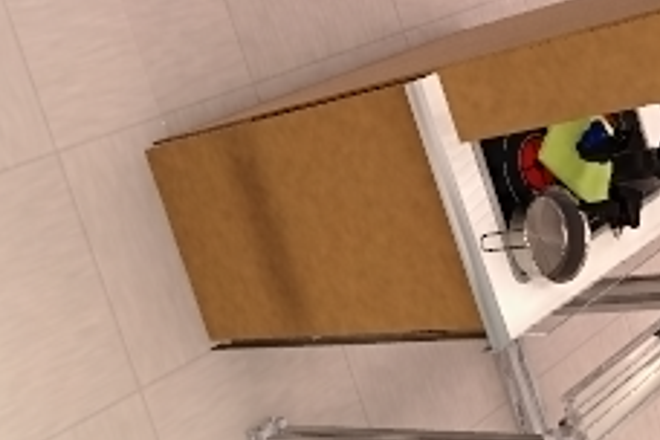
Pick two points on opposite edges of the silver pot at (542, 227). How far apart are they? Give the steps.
Physical size ≈ 9.7 cm
Edges: (544, 280), (555, 185)
Apparent size = √((555 − 544)² + (280 − 185)²) = 96 px
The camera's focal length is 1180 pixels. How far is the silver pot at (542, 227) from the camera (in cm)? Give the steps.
Distance from the camera = focal length × physical size / apparent size = 1180 × 9.7 / 96 = 119.2 cm
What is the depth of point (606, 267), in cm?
128.4
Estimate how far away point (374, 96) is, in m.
1.197
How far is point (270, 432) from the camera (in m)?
1.505
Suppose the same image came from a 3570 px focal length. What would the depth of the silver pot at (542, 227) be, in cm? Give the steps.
Distance from the camera = focal length × physical size / apparent size = 3570 × 9.7 / 96 = 360.7 cm
